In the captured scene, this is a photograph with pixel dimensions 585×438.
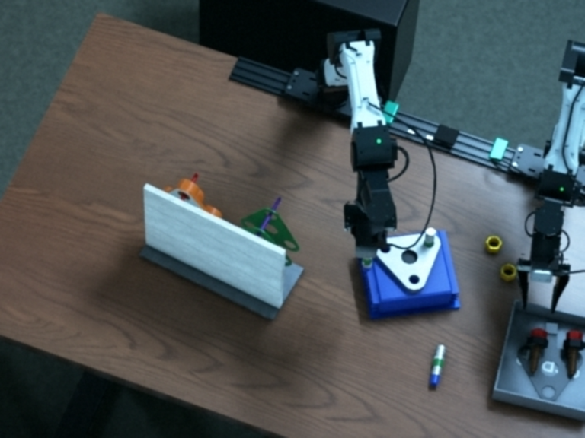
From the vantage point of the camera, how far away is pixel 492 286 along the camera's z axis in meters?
4.668

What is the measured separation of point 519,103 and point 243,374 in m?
1.523

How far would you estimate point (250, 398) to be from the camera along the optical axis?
452.3cm

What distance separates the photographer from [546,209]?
14.470 ft

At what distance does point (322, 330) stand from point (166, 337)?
0.314 m

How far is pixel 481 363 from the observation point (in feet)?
15.025

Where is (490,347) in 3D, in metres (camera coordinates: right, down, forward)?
(0.398, 0.258, 4.598)

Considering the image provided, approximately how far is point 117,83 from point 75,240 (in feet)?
1.294

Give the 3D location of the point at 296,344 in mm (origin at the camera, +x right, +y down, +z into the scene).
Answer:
(8, 251, 4587)

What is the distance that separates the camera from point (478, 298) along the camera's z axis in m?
4.653

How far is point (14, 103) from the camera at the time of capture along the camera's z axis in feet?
18.784

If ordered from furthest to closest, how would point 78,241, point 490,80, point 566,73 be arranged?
point 490,80, point 78,241, point 566,73

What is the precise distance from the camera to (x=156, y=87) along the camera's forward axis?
16.020ft

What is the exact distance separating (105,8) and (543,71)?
1134 mm

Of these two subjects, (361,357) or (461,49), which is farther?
(461,49)

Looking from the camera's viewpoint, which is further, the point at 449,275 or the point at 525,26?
the point at 525,26

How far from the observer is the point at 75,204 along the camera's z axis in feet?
15.522
